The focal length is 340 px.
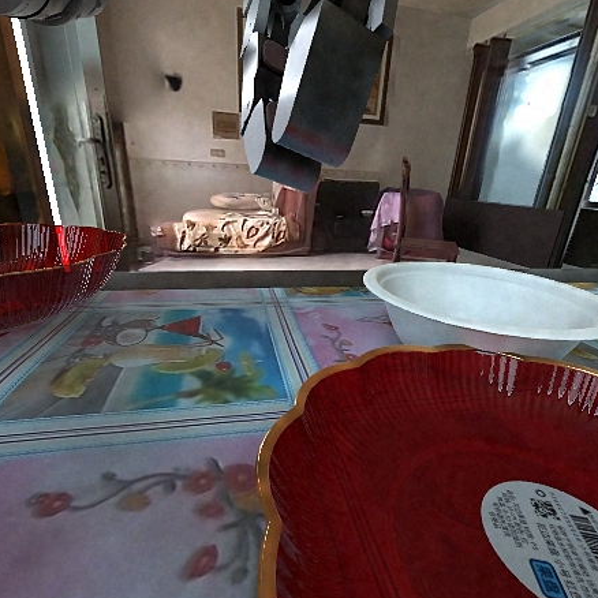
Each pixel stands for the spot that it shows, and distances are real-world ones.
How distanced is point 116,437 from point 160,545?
0.174 feet

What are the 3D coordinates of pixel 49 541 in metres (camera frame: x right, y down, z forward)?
(-0.070, 0.069, 0.094)

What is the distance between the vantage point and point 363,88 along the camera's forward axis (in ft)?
0.508

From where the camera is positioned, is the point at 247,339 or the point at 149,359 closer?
the point at 149,359

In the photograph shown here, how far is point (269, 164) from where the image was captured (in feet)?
0.579

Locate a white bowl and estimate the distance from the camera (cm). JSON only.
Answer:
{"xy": [451, 298], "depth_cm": 25.1}

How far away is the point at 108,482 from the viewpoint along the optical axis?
113mm

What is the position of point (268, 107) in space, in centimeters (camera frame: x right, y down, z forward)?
(-1.6, -10.1, 18.5)

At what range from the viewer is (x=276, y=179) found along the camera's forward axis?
185 millimetres

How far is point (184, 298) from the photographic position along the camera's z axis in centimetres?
28.9

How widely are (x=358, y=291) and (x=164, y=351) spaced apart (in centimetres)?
19.0

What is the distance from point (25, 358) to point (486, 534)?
0.226 m

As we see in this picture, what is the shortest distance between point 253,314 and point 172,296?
7.9 centimetres

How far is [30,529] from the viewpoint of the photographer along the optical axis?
0.320 ft

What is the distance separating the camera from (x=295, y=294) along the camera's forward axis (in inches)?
12.28

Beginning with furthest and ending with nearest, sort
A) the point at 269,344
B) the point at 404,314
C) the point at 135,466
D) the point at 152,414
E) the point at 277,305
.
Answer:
the point at 277,305
the point at 269,344
the point at 404,314
the point at 152,414
the point at 135,466

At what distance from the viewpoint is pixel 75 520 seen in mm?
100

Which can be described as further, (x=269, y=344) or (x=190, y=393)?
(x=269, y=344)
